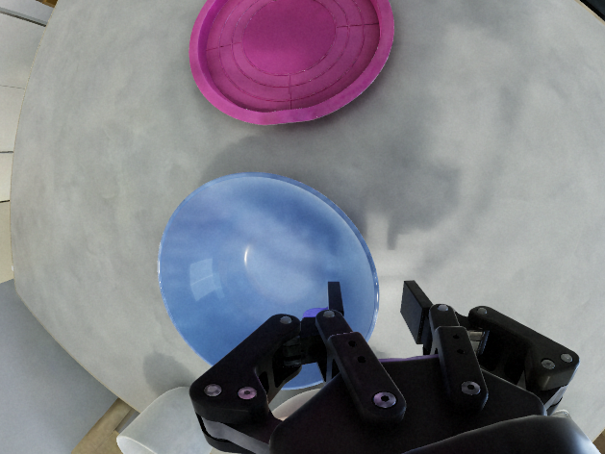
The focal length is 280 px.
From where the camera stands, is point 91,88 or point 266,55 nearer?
point 266,55

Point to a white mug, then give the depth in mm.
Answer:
(178, 451), 196 mm

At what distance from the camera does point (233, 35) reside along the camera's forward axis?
0.683ft

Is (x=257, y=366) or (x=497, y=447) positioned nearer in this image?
(x=497, y=447)

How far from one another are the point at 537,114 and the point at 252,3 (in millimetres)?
275

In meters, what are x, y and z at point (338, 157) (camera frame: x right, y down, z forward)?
(0.028, -0.054, 0.213)

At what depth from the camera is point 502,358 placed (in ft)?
0.29

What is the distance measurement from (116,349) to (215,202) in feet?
1.01

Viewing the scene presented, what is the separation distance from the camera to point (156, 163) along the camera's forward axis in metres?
0.25

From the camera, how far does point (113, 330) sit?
0.31 m

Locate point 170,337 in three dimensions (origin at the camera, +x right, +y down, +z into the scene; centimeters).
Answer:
(-15.2, 12.7, 28.2)

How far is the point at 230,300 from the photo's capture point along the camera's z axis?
23.2cm

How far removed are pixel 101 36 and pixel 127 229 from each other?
26.3 centimetres

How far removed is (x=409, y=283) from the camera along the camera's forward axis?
15.3 centimetres

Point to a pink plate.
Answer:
(301, 36)

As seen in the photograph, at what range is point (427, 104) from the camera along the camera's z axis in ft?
0.63

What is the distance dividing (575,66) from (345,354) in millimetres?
327

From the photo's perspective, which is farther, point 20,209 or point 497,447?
point 20,209

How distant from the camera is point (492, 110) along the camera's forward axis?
0.18m
